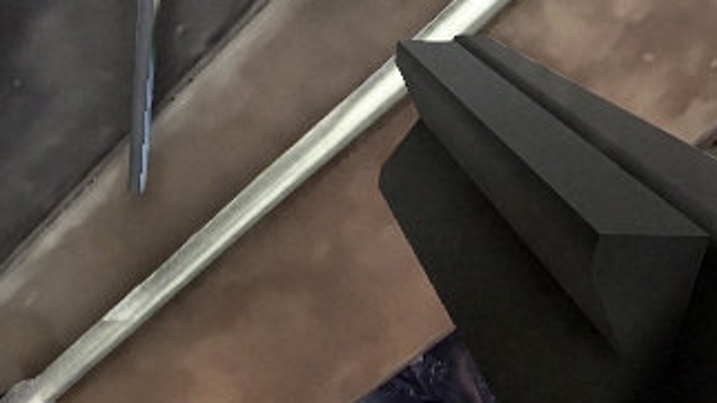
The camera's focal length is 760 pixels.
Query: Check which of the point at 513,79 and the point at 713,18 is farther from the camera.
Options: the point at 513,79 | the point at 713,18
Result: the point at 713,18
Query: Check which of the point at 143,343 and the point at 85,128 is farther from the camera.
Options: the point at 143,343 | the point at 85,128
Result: the point at 143,343
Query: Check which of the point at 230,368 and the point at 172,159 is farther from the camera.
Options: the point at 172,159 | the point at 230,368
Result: the point at 230,368
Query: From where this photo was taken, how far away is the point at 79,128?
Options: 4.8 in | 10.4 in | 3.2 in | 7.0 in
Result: 7.0 in
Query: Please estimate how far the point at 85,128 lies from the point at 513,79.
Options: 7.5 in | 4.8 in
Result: 4.8 in
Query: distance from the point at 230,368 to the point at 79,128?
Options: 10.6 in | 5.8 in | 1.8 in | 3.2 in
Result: 3.2 in
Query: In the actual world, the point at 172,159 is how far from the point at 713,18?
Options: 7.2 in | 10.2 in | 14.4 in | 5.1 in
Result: 5.1 in
